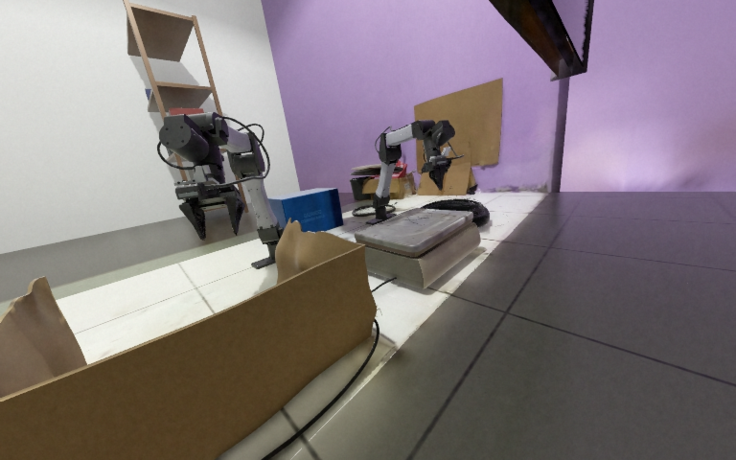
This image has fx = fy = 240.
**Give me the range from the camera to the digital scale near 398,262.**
Roughly 62.5 centimetres

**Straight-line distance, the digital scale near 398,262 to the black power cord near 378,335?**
Roughly 23.0 centimetres

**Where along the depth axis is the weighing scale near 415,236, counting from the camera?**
Roughly 64.5 centimetres

